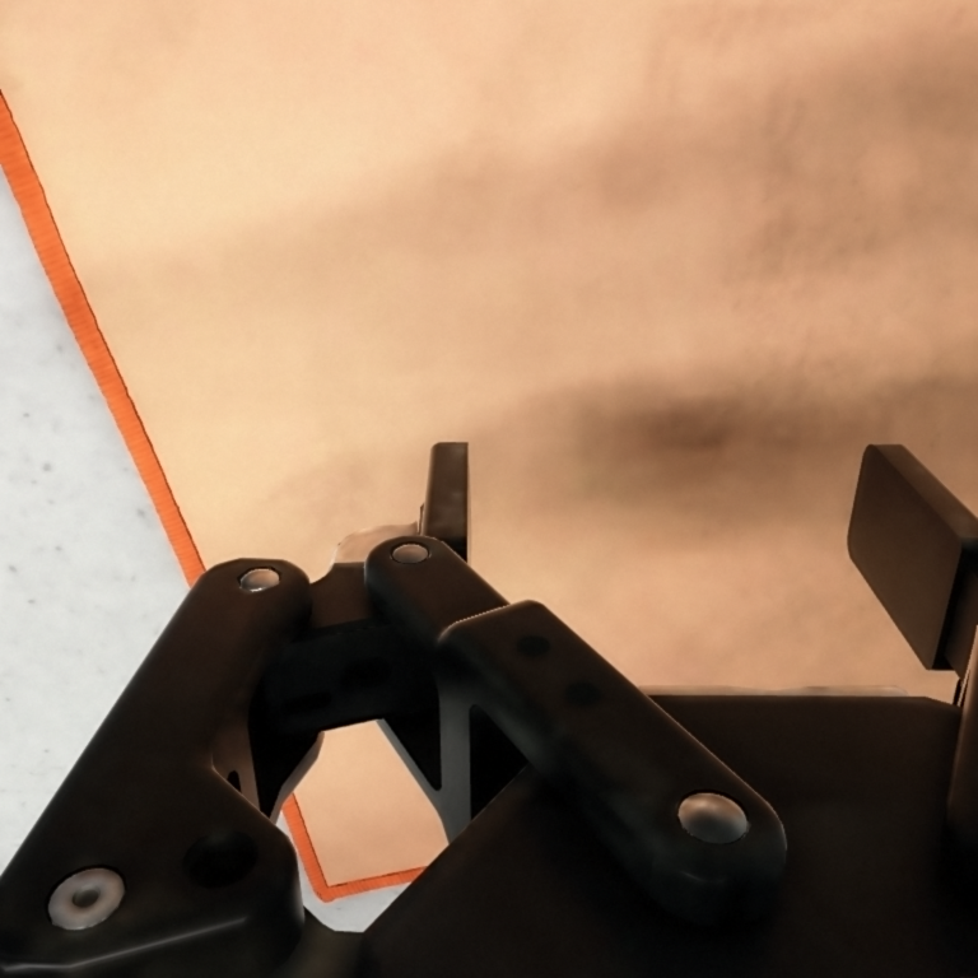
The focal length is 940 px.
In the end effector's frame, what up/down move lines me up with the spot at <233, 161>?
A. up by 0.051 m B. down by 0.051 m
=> A.
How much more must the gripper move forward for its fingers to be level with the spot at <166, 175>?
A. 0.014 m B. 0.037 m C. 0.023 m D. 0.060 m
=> B.
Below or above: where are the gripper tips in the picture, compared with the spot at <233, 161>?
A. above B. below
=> B.
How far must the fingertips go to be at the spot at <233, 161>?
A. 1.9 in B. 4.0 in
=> B.
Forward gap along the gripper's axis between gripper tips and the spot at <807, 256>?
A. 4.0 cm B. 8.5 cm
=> A.
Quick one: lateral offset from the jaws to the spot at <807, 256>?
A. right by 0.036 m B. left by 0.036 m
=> A.
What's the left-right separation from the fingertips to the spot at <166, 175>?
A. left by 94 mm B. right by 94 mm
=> A.
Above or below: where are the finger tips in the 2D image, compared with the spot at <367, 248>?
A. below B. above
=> A.
